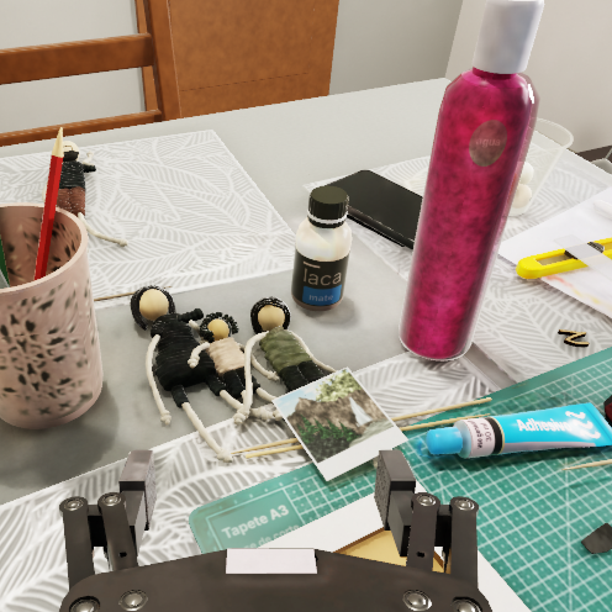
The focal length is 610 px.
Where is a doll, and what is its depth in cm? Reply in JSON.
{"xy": [180, 334], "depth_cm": 45.3}
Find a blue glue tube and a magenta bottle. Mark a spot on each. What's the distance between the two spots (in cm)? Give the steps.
Blue glue tube: pixel (584, 426), depth ~ 40.1 cm
Magenta bottle: pixel (473, 111), depth ~ 33.6 cm
Gap in the image plane ~ 20.5 cm
Depth gap = 40.1 - 33.6 = 6.5 cm
Distance = sqrt(gap in the image plane**2 + depth gap**2) = sqrt(20.5**2 + 6.5**2) = 21.5 cm
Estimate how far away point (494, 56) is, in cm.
32.6
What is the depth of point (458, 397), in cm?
43.0
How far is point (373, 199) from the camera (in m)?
0.607
